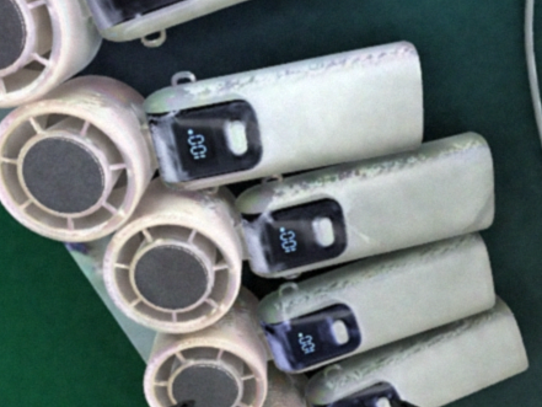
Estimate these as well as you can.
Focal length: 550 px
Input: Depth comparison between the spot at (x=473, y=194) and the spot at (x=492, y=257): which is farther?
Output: spot at (x=492, y=257)
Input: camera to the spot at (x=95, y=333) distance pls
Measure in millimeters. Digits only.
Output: 306
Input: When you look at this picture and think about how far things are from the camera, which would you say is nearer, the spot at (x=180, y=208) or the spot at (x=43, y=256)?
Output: spot at (x=180, y=208)
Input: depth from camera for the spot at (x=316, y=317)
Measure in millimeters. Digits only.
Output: 243
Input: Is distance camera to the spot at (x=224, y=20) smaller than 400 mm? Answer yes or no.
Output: yes
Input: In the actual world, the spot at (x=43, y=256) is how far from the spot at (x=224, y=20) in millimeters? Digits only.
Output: 154
